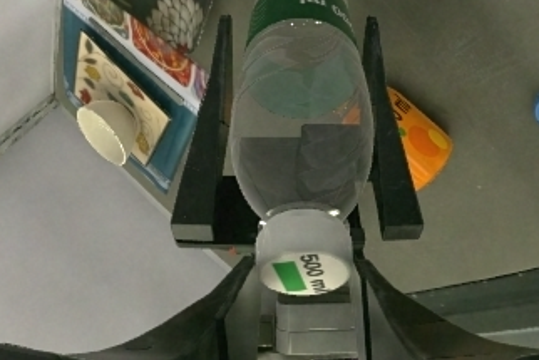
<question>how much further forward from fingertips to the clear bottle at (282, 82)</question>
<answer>roughly 57 mm</answer>
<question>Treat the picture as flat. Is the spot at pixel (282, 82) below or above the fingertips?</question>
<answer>above</answer>
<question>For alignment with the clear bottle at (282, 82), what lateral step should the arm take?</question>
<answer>8 mm left</answer>
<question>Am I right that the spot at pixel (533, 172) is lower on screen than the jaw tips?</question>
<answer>no</answer>
